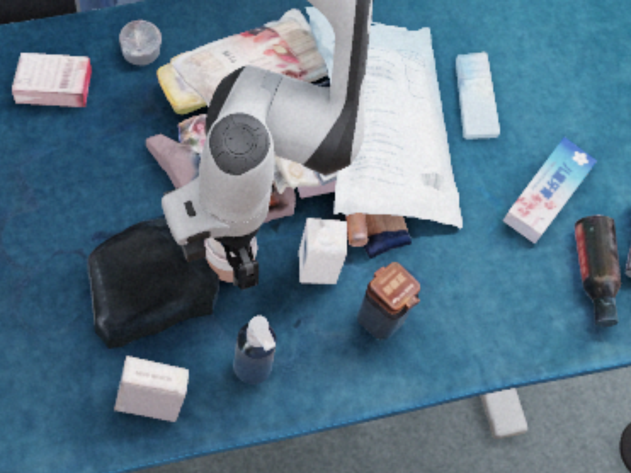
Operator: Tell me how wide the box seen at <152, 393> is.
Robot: Roughly 0.3 ft
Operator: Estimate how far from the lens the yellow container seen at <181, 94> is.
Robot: Roughly 5.6 ft
